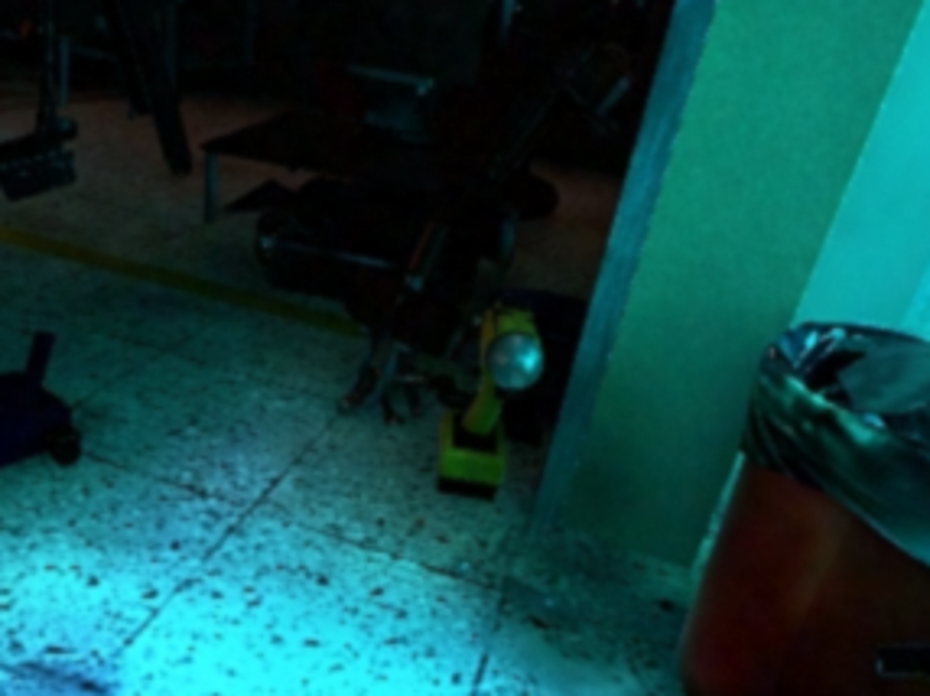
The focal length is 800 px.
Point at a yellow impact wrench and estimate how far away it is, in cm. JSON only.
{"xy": [518, 359], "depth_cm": 87.7}
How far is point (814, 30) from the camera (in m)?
0.707
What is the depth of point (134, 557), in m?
0.818
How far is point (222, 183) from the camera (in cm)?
220.7
